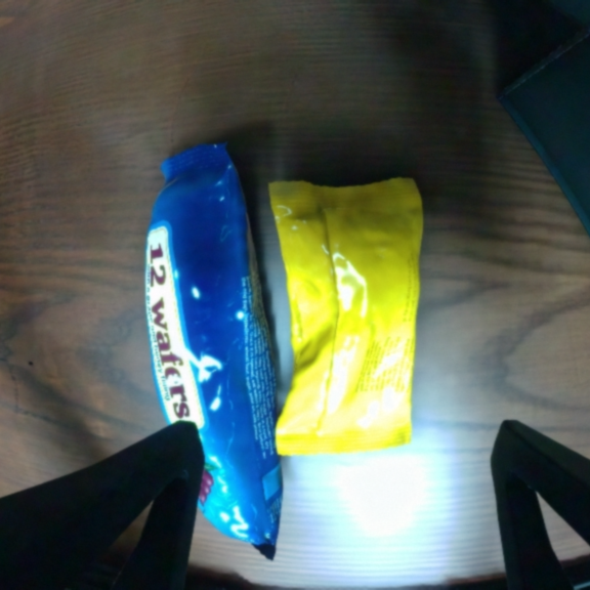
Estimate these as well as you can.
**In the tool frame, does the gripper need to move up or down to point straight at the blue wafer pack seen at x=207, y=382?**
Down.

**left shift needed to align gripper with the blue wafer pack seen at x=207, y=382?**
Yes.

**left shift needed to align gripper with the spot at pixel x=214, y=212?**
Yes.

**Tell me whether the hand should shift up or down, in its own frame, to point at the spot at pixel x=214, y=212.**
Up.

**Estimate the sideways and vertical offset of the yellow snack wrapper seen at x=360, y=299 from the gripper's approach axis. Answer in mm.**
Right by 4mm; up by 12mm.

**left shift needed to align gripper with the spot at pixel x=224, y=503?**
Yes.

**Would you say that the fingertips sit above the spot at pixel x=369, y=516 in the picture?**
Yes.

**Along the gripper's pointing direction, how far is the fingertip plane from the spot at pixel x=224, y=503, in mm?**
36mm.

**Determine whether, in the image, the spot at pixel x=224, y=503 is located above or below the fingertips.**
Below.

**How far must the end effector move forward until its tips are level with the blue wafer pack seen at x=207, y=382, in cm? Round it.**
5cm.

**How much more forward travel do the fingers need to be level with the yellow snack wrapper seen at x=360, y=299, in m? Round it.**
0.06m.

